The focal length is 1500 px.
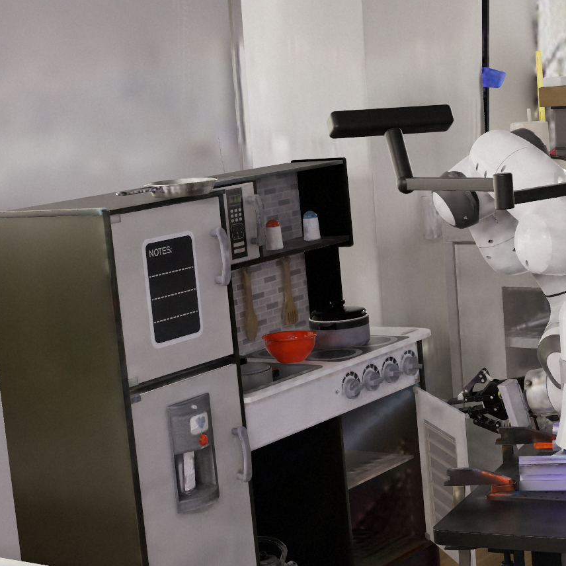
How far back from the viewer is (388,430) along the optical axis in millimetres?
3183

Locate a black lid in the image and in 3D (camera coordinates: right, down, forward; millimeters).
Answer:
(323, 314), at (82, 63, 3013)

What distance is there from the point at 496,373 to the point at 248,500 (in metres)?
0.92

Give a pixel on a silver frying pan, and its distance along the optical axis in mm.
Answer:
[164,192], 2474 mm

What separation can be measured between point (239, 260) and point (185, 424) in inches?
18.82

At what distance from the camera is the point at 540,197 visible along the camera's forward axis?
1.88 metres

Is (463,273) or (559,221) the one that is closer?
(559,221)

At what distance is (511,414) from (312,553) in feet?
1.62

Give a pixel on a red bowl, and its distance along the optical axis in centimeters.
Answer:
(287, 344), 288.2 centimeters

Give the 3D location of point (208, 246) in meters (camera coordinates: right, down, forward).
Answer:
(-0.127, -0.062, 2.558)

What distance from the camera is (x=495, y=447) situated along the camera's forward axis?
3.41 m

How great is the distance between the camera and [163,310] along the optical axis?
2467mm

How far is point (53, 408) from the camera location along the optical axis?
2.49 m

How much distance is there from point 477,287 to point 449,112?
1.35 m

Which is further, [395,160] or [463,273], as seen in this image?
[463,273]

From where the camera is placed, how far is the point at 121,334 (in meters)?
2.38

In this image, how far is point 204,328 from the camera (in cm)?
255.1

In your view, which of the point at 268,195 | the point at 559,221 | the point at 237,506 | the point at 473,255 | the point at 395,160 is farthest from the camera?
the point at 473,255

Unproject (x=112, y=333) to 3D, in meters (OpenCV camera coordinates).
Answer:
(-0.270, 0.080, 2.378)

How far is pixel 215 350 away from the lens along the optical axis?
8.449ft
